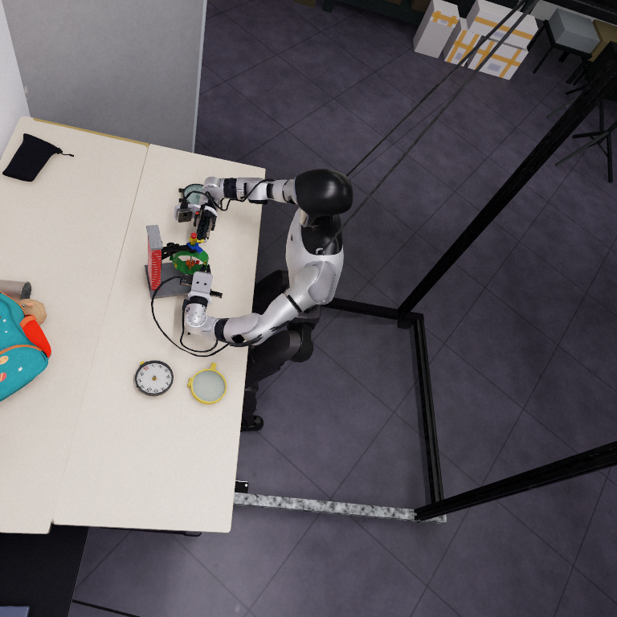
In this photo, of the black drawstring pouch at [39, 154] and the dial at [157, 380], the more distant one is the black drawstring pouch.
In this photo, of the glass at [212, 390] and pixel [357, 217], the more distant one is pixel [357, 217].
In this photo, of pixel [34, 298] and pixel [246, 438], the more distant one is pixel [246, 438].
In this photo, of pixel [221, 331] and pixel [502, 615], the more distant one is pixel [502, 615].
In this photo, of pixel [112, 188] and pixel [384, 258], the more distant one is pixel [384, 258].
The Euclidean distance from pixel [246, 438] to the glass at [212, 390] measures 3 feet.
Measured point to point, the black drawstring pouch at [39, 154] and the dial at [157, 380] are 3 feet apart.
